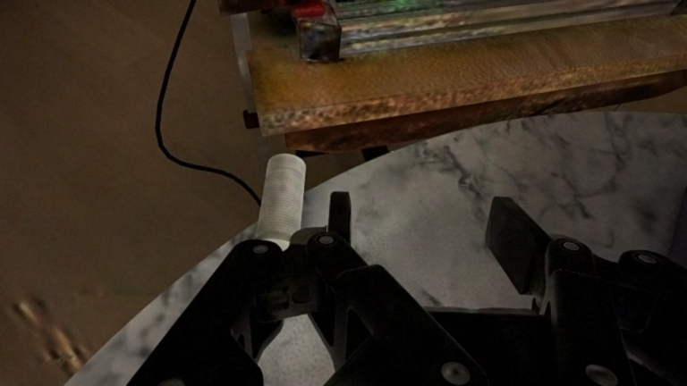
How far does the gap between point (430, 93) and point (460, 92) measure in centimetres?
3.5

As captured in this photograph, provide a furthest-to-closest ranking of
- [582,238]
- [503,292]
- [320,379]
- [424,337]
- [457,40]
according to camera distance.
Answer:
[457,40] → [582,238] → [503,292] → [320,379] → [424,337]

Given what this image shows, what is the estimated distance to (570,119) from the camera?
36.5 cm

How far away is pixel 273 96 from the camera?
1.305 ft

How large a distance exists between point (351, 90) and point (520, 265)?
12.00 inches

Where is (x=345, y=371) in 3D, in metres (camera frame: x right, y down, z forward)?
(0.000, 0.034, 0.077)

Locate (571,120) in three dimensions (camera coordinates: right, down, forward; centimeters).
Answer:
(20.5, -6.6, 36.4)

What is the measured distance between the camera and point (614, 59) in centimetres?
45.9

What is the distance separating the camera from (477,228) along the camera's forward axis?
0.30 m

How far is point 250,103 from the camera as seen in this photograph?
1.623 ft

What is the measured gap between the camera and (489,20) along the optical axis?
0.44 meters

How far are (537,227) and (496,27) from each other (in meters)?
0.39

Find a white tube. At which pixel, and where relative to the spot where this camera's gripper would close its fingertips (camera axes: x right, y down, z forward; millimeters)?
(287, 219), offset (-67, 10, 95)

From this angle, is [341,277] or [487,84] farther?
[487,84]

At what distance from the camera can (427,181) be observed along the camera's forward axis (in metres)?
0.32

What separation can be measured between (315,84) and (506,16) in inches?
8.96

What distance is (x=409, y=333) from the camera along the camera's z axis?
77 millimetres

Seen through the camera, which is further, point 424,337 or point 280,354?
point 280,354
